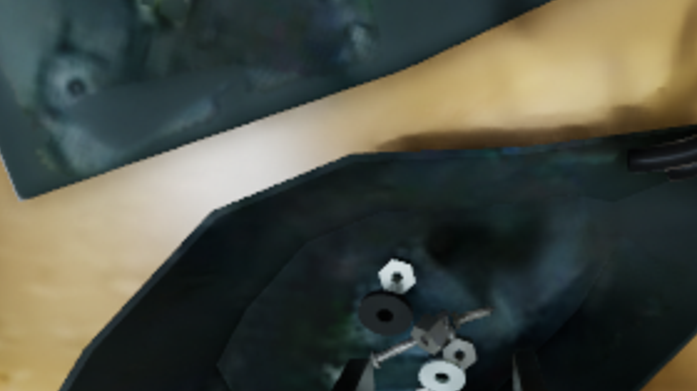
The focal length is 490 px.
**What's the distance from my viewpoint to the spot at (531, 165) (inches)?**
6.4 in

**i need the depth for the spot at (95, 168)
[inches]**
8.6 in

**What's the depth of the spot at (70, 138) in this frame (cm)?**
21.6 cm

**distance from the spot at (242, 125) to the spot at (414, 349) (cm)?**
11.3 cm

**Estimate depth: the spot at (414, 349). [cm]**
20.9 cm

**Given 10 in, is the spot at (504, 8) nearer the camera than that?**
Yes

